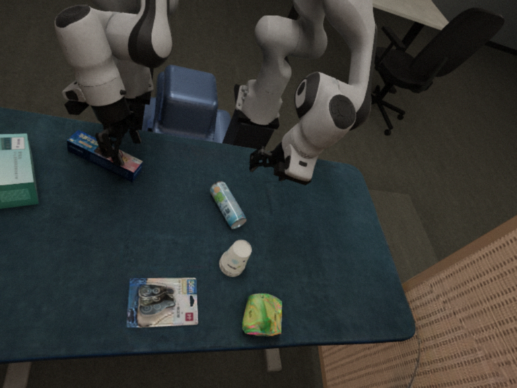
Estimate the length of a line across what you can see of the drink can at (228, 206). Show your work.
Actual size ≈ 15.4 cm
Opposite edges: (214, 183), (240, 226)
Apparent size = √((240 - 214)² + (226 - 183)²) = 50 px
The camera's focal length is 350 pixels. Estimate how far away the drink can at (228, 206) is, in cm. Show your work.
Depth = focal length · actual size / apparent size = 350 · 15.4 / 50 = 107.8 cm
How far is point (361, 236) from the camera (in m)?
1.25
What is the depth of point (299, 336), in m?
0.96
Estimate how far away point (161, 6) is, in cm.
71.5
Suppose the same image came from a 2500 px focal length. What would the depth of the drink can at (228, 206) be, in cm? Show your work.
Depth = focal length · actual size / apparent size = 2500 · 15.4 / 50 = 770.0 cm
